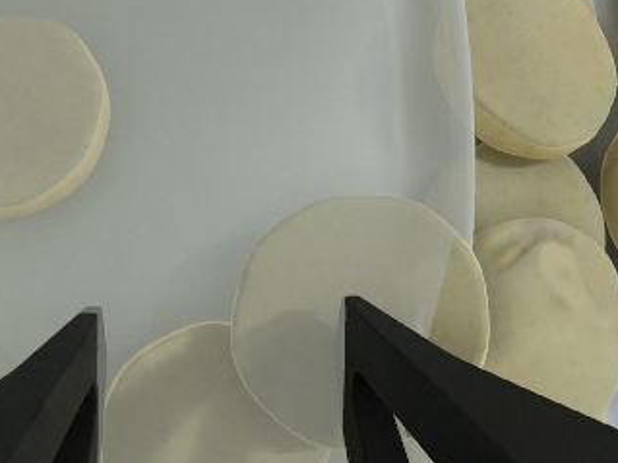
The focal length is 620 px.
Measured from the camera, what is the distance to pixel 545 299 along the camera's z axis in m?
0.14

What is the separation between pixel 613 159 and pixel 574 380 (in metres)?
0.06

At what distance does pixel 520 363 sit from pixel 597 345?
22mm

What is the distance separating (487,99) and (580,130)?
27mm

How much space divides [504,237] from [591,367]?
0.04m

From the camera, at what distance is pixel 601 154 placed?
17.5 cm

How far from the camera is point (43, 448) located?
0.216 feet

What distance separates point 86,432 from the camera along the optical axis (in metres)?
0.10

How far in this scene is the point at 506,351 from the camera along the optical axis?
13.1cm

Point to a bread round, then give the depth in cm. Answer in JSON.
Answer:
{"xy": [465, 283], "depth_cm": 11.9}

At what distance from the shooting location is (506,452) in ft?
0.18

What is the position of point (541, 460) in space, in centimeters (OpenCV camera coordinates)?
(2.3, 2.2, 5.4)

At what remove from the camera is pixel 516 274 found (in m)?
0.14

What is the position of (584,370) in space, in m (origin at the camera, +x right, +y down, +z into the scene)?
(0.065, 0.033, 0.134)

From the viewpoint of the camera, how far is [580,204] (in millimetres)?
155
